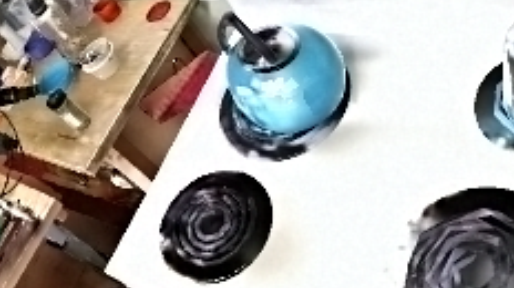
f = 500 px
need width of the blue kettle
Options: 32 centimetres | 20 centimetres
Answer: 20 centimetres
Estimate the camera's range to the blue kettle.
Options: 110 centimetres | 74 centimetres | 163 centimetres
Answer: 74 centimetres
